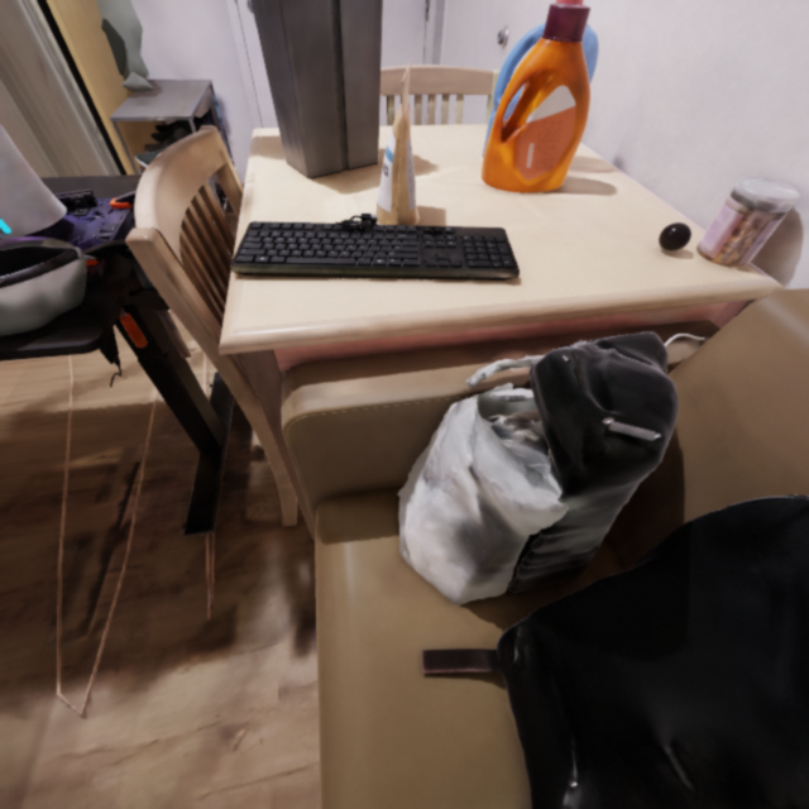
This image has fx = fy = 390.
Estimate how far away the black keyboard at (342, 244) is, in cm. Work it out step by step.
Physical span: about 44.4 cm
Edges: (240, 243), (511, 248)
Apparent span = sqrt((511 - 240)^2 + (248 - 243)^2) = 271 px
Depth = focal length * physical span / apparent span = 390 * 44.4 / 271 = 63.9 cm
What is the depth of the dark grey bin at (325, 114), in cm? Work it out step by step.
Physical span: about 22.5 cm
Edges: (270, 89), (380, 89)
Apparent span = 380 - 270 = 110 px
Depth = focal length * physical span / apparent span = 390 * 22.5 / 110 = 79.8 cm
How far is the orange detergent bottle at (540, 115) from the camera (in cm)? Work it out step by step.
Physical span: about 18.9 cm
Edges: (499, 104), (585, 128)
Apparent span = sqrt((585 - 499)^2 + (128 - 104)^2) = 89 px
Depth = focal length * physical span / apparent span = 390 * 18.9 / 89 = 82.8 cm
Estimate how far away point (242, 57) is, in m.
1.996
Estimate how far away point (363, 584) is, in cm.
60.4
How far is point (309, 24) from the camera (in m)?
0.683
